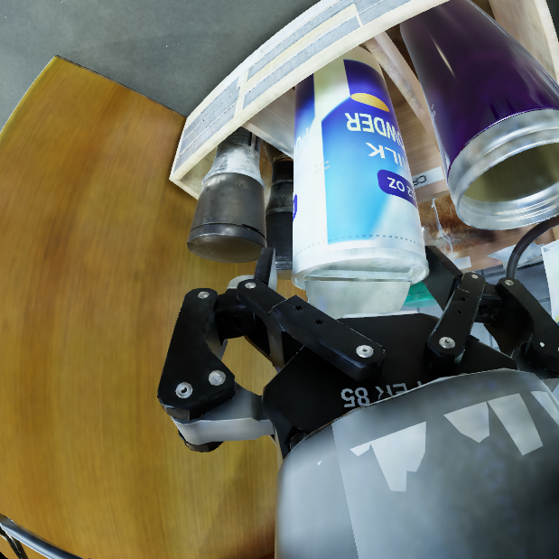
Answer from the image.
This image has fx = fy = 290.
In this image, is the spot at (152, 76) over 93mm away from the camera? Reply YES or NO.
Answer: YES
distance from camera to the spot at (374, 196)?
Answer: It's about 129mm away.
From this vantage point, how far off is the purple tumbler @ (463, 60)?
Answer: 86mm, roughly.
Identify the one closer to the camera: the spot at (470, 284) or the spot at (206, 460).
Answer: The spot at (470, 284) is nearer the lens.
